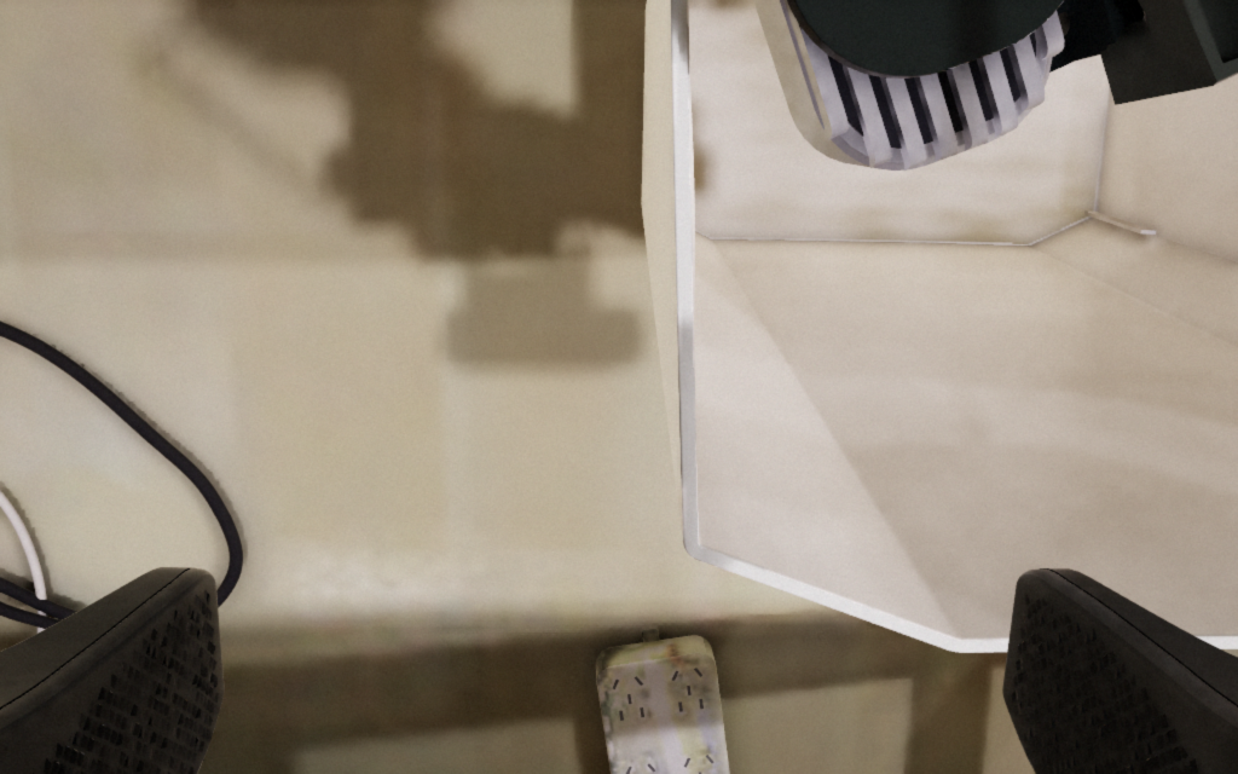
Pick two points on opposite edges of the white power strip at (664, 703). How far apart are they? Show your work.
Real size ≈ 7.2 cm
Edge pixels: (600, 712), (720, 697)
Size in pixels = √((720 − 600)² + (712 − 697)²) = 121 px
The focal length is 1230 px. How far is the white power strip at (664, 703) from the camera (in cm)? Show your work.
Depth = focal length × real size ÷ size in pixels = 1230 × 7.2 ÷ 121 = 73.2 cm
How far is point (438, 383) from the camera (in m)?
0.714
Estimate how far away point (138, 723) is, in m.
0.133
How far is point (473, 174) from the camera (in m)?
0.686
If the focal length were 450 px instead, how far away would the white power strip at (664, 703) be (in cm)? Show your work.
Depth = focal length × real size ÷ size in pixels = 450 × 7.2 ÷ 121 = 26.8 cm
